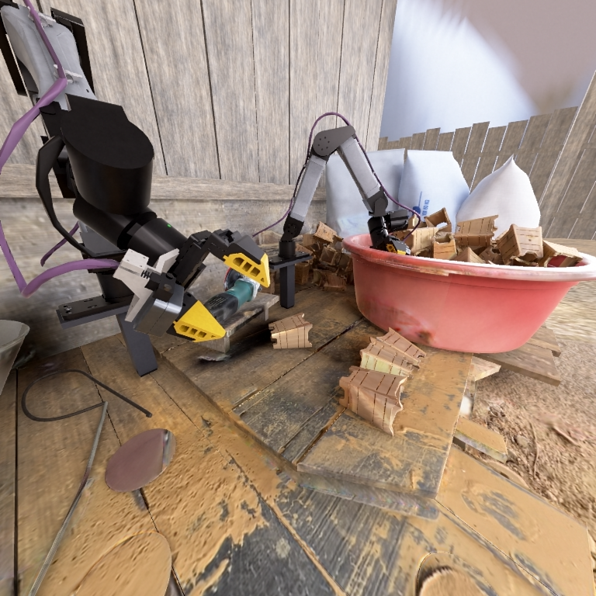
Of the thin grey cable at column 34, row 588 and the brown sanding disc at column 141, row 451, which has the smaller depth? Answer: The thin grey cable.
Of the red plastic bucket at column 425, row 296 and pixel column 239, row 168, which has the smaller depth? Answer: The red plastic bucket at column 425, row 296.
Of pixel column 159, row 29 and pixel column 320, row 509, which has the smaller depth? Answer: Pixel column 320, row 509.
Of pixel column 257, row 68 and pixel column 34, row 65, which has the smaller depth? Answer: Pixel column 34, row 65.
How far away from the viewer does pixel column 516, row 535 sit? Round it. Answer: About 30 centimeters.
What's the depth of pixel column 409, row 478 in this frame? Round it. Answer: About 34 centimeters.
